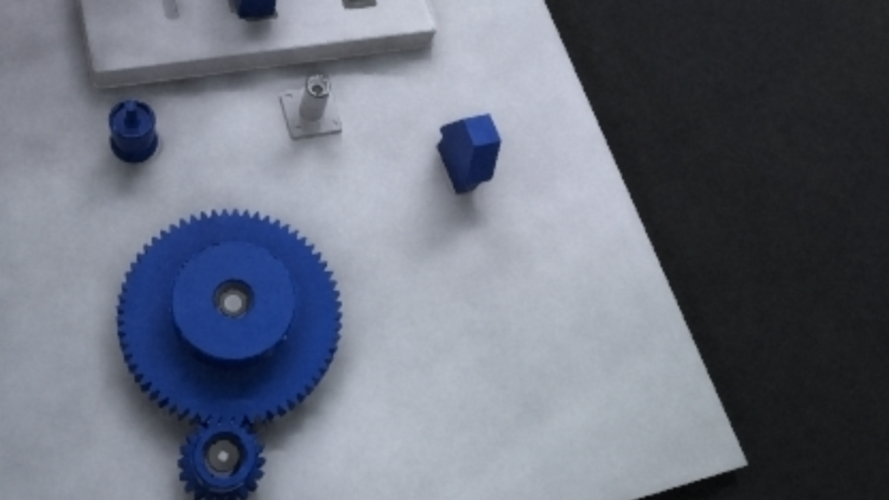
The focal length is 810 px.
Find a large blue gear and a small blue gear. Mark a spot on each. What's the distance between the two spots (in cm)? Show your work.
Large blue gear: at (184, 317), depth ≈ 21.1 cm
Small blue gear: at (199, 475), depth ≈ 19.6 cm
Difference in the image plane ≈ 3.7 cm
Depth difference = 21.1 − 19.6 = 1.5 cm
Total distance = √(difference in the image plane² + depth difference²) = √(3.7² + 1.5²) = 4.0 cm
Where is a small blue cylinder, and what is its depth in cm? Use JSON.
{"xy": [125, 125], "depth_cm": 23.9}
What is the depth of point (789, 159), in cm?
30.2
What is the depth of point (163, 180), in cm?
24.8
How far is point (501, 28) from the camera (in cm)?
29.6
